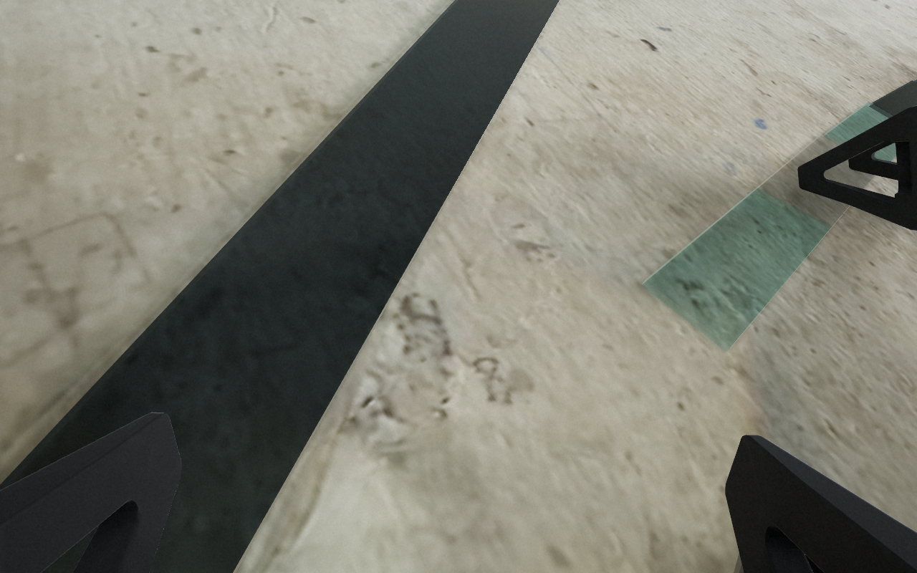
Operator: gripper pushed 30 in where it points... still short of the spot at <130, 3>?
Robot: No.
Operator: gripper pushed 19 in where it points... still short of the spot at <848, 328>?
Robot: No.
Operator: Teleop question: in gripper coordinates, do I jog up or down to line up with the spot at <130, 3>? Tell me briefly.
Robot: Go up.
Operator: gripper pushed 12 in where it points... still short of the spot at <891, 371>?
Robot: No.
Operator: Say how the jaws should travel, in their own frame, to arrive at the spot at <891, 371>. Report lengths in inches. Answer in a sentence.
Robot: The gripper should go 8.3 in to the right, 4.3 in down and 6.7 in forward.
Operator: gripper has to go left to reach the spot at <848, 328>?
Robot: No.
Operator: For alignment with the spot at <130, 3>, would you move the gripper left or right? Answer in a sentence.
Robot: In the photo, the spot at <130, 3> is found to the left of the gripper.
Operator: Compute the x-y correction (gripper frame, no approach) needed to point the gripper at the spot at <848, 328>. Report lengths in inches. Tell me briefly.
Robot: You'd move 7.8 in to the right and 3.9 in down.
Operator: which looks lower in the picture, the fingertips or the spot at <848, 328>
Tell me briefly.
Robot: The fingertips are lower in the picture.
